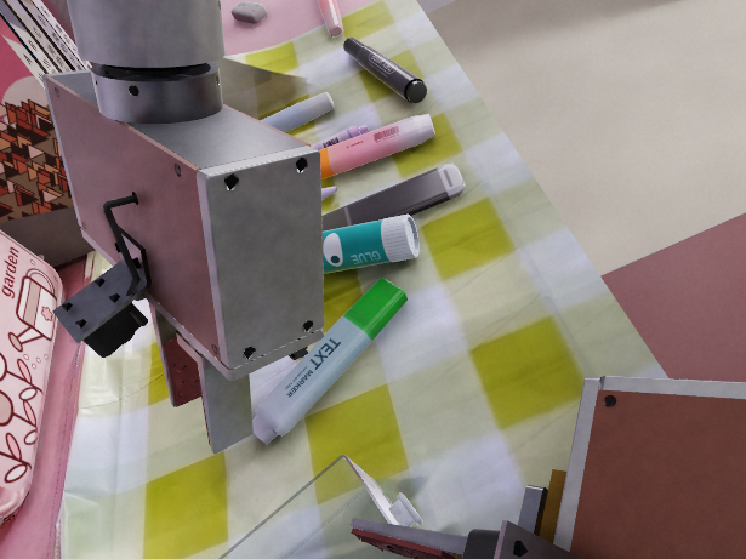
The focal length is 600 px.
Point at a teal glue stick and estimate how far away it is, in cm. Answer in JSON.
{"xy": [366, 239], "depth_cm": 39.3}
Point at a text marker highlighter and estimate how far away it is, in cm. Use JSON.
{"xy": [309, 382], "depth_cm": 35.7}
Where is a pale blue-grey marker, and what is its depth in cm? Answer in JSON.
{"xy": [286, 121], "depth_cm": 52.9}
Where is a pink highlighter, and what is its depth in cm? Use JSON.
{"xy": [330, 159], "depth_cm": 47.7}
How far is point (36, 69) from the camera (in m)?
0.440
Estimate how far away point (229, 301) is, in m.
0.210
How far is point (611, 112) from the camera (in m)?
1.436
